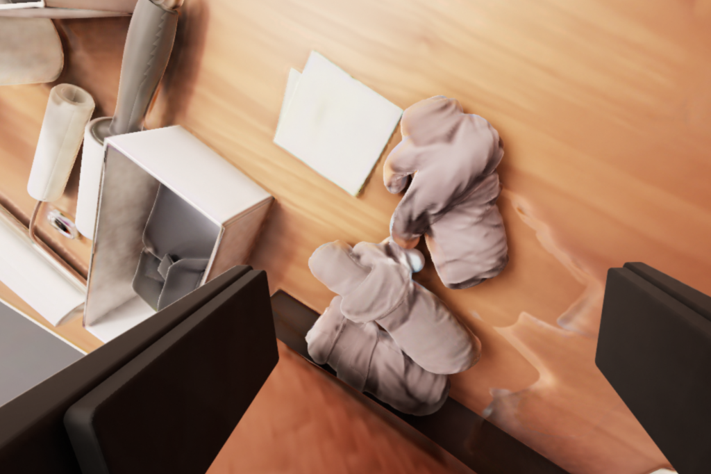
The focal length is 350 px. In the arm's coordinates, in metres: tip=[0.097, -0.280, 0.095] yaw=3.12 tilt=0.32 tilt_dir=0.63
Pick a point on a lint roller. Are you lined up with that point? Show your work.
Lint roller: at (146, 76)
Where the gripper would land: (488, 164)
Gap right in the picture ≈ -0.220 m
Gap up in the picture ≈ 0.047 m
Picture right, in the arm's axes = (cos(yaw), sin(yaw)) = (cos(3.12), sin(3.12)) = (-1.000, 0.022)
Picture up, in the arm's axes = (-sin(yaw), cos(yaw)) = (-0.022, -1.000)
Move = gap right × picture right + gap up × picture up = -0.220 × (-1.000, 0.022) + 0.047 × (-0.022, -1.000) = (0.219, -0.052) m
Goal = tip + move = (0.097, -0.280) + (0.219, -0.052) = (0.316, -0.332) m
Distance to move = √(0.219² + (-0.052)²) = 0.225 m
Lined up (within 0.02 m)? 0.225 ≥ 0.02, so no
